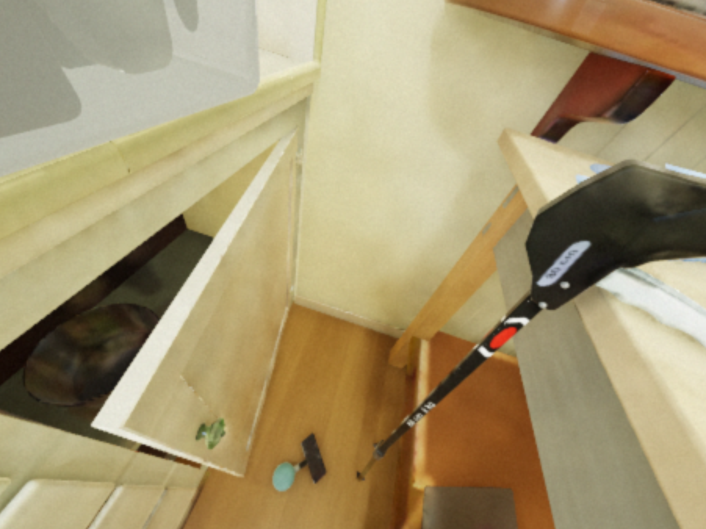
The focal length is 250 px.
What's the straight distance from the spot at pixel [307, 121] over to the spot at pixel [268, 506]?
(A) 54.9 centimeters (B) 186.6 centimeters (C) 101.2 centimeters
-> (C) 101.2 centimeters
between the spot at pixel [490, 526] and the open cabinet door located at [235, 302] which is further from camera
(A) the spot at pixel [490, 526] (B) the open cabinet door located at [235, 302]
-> (A) the spot at pixel [490, 526]
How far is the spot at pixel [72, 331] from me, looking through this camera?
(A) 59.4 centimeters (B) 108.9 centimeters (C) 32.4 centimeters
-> (A) 59.4 centimeters
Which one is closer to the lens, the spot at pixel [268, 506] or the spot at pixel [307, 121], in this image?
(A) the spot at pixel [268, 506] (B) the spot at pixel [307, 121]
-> (B) the spot at pixel [307, 121]
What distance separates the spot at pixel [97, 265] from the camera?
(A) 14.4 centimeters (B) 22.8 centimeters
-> (B) 22.8 centimeters
